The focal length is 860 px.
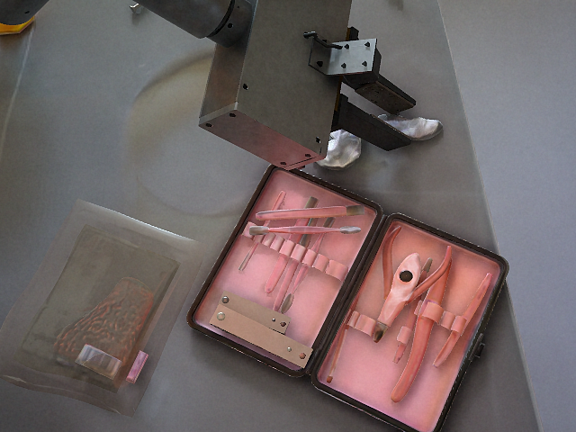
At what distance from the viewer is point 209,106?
586mm

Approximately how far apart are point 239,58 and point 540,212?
688mm

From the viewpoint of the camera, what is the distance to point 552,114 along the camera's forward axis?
1199 millimetres

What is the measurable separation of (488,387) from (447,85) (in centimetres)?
25.4

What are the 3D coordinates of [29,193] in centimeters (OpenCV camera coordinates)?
(-21.3, -1.9, 70.8)

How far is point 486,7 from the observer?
50.01 inches

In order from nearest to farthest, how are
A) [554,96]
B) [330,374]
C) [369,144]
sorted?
[330,374] < [369,144] < [554,96]

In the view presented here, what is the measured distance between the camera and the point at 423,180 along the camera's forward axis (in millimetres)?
689

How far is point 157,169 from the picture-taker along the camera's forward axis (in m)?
0.708

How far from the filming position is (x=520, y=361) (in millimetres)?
631

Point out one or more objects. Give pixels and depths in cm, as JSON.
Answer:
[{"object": "pink cuticle nipper", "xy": [395, 296], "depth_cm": 64.5}, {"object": "translucent plastic packet", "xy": [109, 332], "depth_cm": 64.8}, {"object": "pink manicure case", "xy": [355, 265], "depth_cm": 65.4}]

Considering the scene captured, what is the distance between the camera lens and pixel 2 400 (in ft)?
2.119

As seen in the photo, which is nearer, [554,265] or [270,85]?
[270,85]

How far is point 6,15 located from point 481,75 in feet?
2.667

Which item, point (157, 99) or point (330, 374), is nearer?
point (330, 374)

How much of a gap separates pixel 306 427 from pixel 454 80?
312 millimetres

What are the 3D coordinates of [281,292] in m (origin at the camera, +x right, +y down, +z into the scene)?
(-0.005, 0.059, 0.657)

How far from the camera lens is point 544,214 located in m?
1.146
